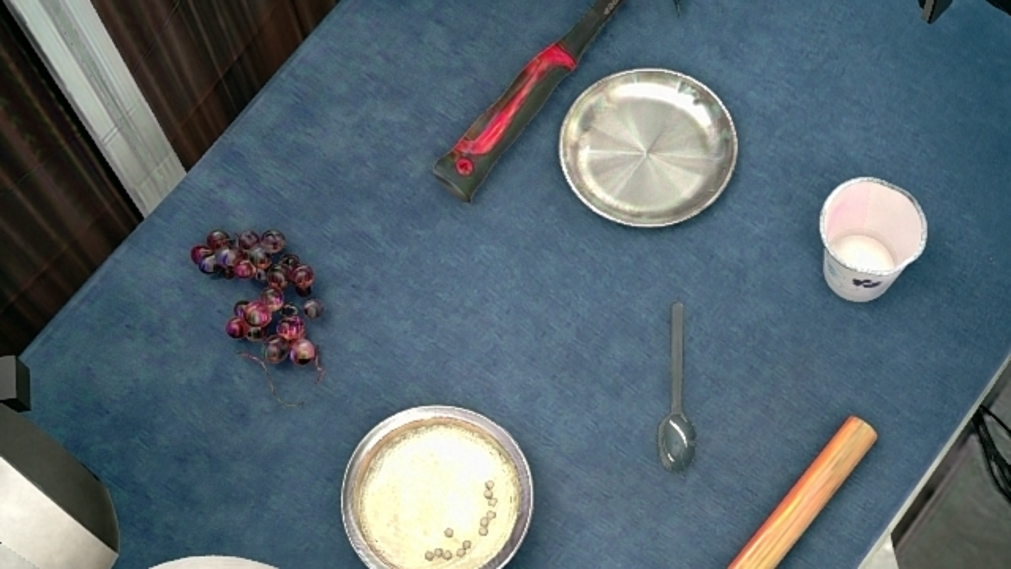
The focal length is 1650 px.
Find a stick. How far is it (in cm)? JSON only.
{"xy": [853, 433], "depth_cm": 118.8}
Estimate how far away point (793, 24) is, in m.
1.336
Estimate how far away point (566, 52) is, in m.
1.312
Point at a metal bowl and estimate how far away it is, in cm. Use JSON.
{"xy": [495, 437], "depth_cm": 118.5}
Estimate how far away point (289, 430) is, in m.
1.237
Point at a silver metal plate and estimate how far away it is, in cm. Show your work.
Pixel: (681, 131)
Edge pixels: (559, 147), (737, 147)
Size in the image = 737 - 559 = 178 px
Actual size: about 13.9 cm
Distance = focal length * actual size / size in the image = 1650 * 13.9 / 178 = 128.8 cm
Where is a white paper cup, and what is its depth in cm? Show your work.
Pixel: (853, 236)
Edge pixels: (826, 199), (901, 271)
Size in the image = sqrt((901 - 826)^2 + (271 - 199)^2) = 104 px
Actual size: about 7.4 cm
Distance = focal length * actual size / size in the image = 1650 * 7.4 / 104 = 117.4 cm
